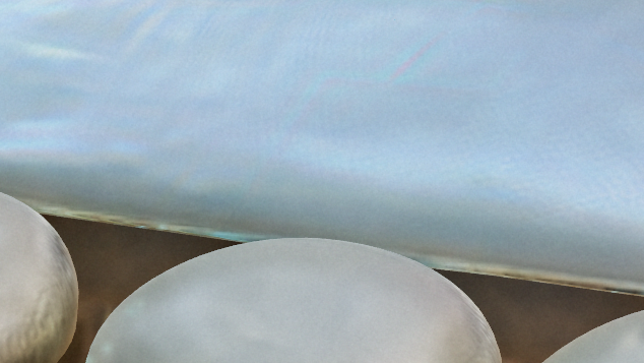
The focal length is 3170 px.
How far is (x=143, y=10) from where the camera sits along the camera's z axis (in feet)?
2.904

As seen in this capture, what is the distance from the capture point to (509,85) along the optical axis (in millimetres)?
810

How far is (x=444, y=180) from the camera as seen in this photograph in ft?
2.601

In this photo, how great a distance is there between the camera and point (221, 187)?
811 mm

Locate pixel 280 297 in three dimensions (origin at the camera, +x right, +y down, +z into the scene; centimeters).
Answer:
(-1.0, 2.7, 74.3)

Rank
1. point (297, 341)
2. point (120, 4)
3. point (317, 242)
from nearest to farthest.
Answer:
point (297, 341) < point (317, 242) < point (120, 4)

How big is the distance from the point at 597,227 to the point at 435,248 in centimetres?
4.0

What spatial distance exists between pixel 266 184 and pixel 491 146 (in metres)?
0.059

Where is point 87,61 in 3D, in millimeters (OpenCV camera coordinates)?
(-64, -33, 866)

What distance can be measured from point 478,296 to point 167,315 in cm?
9.5

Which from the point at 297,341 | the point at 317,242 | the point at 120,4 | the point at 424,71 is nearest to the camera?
the point at 297,341

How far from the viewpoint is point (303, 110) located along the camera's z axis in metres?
0.826

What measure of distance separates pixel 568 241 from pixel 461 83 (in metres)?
0.067

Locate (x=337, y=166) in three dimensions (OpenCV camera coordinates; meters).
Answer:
(0.004, -0.004, 0.806)

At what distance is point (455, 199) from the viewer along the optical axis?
0.787 metres

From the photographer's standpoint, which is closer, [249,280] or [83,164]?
[249,280]

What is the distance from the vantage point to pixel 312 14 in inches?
33.99

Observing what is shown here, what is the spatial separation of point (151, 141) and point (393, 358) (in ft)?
0.448

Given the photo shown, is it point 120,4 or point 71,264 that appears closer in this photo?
point 71,264

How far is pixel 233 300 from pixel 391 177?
73 mm

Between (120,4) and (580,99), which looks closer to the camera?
(580,99)

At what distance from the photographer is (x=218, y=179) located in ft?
2.668

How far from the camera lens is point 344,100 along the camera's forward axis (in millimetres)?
825
